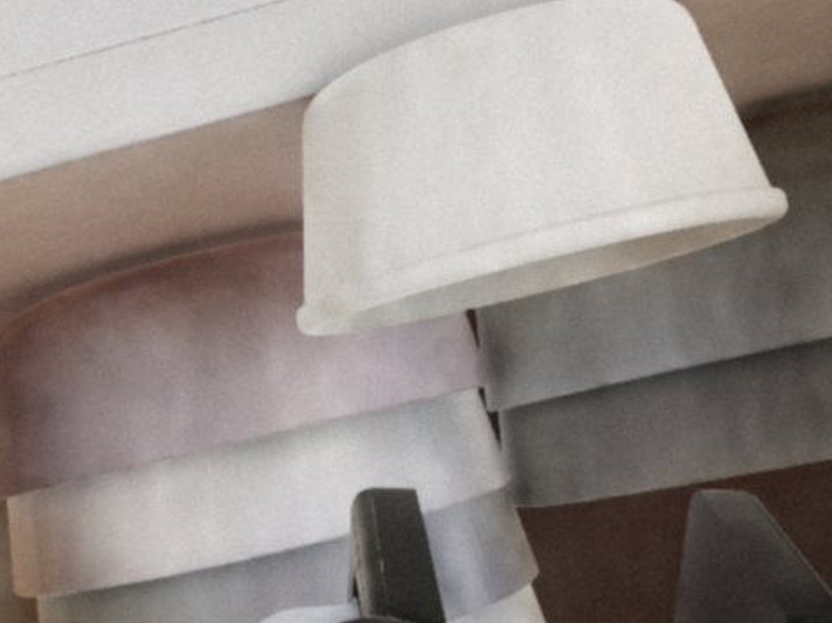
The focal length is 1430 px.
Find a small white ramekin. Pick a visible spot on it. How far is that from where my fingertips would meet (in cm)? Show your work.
Where the fingertips would meet: at (539, 561), depth ≈ 17.3 cm
Small white ramekin: at (466, 172), depth ≈ 23.7 cm
Ahead = object depth − fingertip depth = 23.7 − 17.3 = 6.4 cm
Right of the fingertips ≈ 0.0 cm
Down from the fingertips ≈ -6.3 cm
Distance = √(ahead² + right² + down²) = √(6.4² + 0.0² + (-6.3)²) = 9.0 cm
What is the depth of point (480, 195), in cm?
23.5
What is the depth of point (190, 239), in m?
0.410
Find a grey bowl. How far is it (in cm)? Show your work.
Pixel: (780, 385)
Edges: (765, 351), (789, 466)
Apparent size = √((789 − 765)² + (466 − 351)²) = 117 px
Physical size ≈ 3.3 cm
Distance = focal length × physical size ÷ apparent size = 1430 × 3.3 ÷ 117 = 40.3 cm
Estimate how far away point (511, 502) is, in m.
0.469
